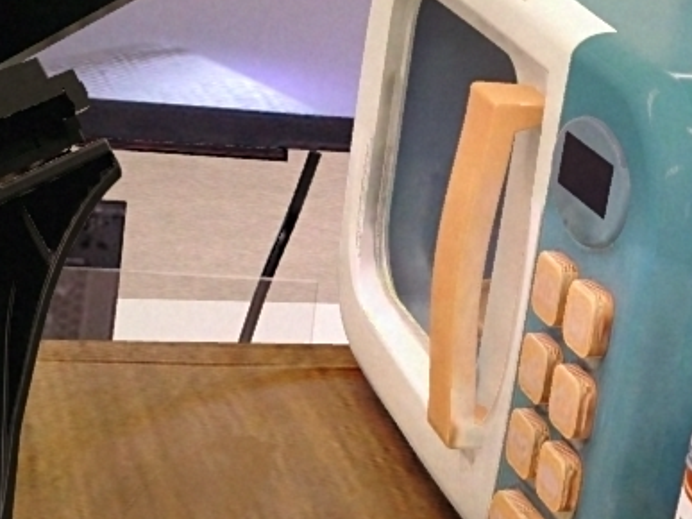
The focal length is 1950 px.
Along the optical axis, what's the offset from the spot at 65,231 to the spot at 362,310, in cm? Estimated 19.4 cm.
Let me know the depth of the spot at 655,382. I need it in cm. Somewhere near 48.1 cm.
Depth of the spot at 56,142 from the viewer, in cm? Roughly 49.4 cm.
